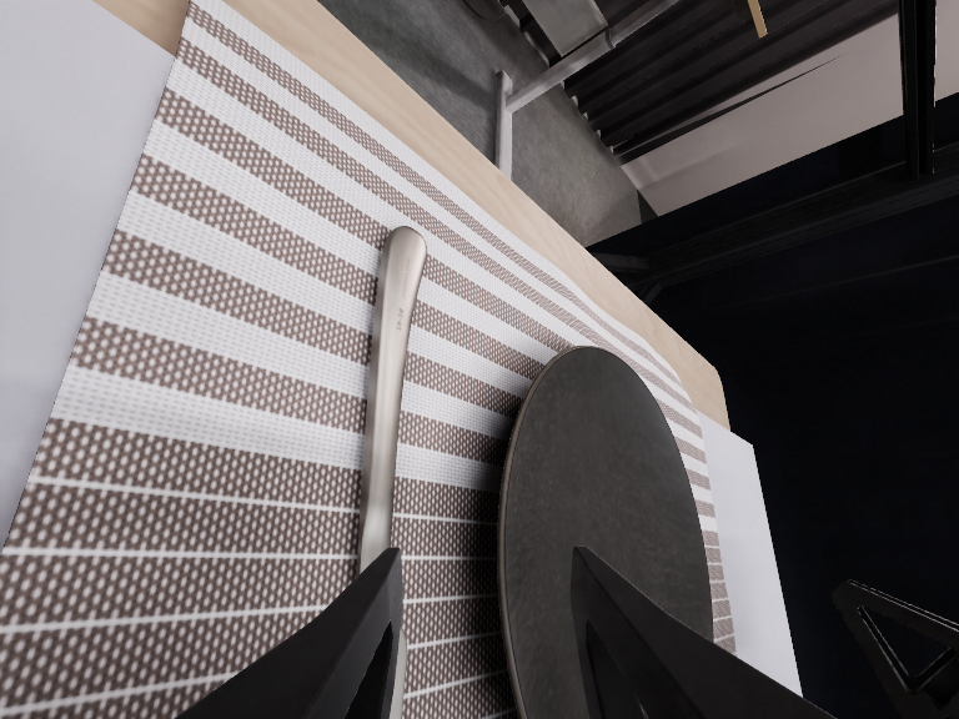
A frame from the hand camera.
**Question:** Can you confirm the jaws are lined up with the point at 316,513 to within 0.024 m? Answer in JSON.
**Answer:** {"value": false}

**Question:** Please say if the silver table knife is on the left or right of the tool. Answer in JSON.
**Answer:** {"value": "left"}

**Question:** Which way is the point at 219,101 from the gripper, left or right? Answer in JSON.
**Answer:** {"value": "left"}

